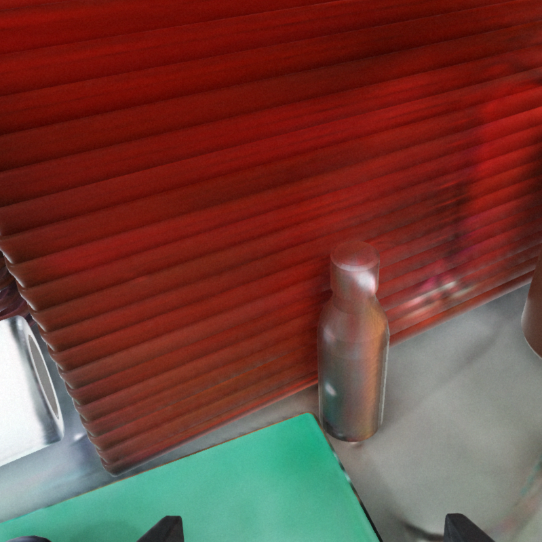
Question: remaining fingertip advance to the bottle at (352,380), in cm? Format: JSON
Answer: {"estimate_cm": 14.1}

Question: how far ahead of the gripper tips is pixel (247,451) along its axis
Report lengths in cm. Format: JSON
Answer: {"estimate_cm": 14.1}

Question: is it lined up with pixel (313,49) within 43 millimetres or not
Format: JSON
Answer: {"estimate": false}

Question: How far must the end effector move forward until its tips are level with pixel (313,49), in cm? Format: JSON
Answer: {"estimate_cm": 12.2}

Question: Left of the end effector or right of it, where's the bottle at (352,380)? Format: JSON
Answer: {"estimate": "right"}

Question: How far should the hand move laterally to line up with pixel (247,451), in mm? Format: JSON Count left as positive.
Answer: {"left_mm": 30}

